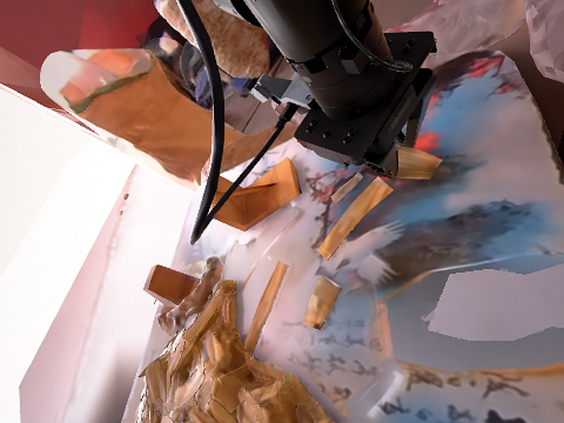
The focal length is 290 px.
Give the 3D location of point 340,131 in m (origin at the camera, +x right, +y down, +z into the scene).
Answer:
(0.041, -0.057, 0.200)

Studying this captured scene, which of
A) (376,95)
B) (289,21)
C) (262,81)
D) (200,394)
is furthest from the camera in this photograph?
(200,394)

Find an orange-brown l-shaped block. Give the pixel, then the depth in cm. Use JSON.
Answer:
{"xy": [256, 195], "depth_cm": 42.0}

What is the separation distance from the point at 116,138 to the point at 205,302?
849mm

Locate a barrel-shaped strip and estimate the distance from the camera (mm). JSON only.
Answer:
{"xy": [410, 160], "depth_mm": 263}

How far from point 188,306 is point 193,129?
844 mm

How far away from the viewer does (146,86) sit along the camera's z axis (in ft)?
3.413

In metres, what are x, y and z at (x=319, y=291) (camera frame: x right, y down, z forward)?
(0.039, 0.083, 0.294)

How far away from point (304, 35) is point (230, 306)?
0.317 meters

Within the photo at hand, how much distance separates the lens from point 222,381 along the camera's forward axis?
28.7 centimetres

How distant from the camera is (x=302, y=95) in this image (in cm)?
22.8

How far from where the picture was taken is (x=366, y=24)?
0.517 ft

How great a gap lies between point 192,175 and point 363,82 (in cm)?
111.6

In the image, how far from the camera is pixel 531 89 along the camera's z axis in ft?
0.818

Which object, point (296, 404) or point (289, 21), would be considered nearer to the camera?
point (289, 21)

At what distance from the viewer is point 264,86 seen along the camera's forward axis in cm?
25.4

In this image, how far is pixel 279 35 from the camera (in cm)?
15.4

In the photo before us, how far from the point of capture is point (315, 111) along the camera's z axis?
8.84 inches

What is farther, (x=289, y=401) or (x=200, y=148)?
(x=200, y=148)
